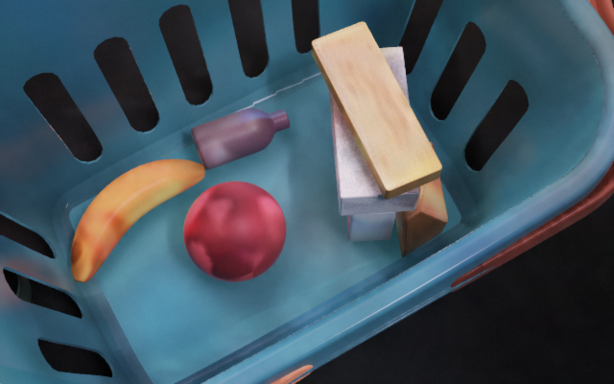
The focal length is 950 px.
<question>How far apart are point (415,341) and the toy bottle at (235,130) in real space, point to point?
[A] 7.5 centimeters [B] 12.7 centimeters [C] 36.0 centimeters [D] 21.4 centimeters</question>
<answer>[B]</answer>
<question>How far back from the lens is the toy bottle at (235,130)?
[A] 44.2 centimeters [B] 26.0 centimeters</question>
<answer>[A]</answer>
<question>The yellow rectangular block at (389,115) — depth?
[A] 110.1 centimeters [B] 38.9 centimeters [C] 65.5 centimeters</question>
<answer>[B]</answer>
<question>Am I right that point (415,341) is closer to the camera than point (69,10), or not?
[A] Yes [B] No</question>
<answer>[B]</answer>
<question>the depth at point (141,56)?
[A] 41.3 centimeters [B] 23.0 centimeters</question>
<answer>[A]</answer>
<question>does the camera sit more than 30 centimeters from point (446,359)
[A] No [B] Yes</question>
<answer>[B]</answer>
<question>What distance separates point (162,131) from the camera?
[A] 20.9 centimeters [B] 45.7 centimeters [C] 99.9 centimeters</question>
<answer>[B]</answer>
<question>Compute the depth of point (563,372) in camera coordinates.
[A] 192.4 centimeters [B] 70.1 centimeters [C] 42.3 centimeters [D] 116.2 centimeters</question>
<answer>[C]</answer>
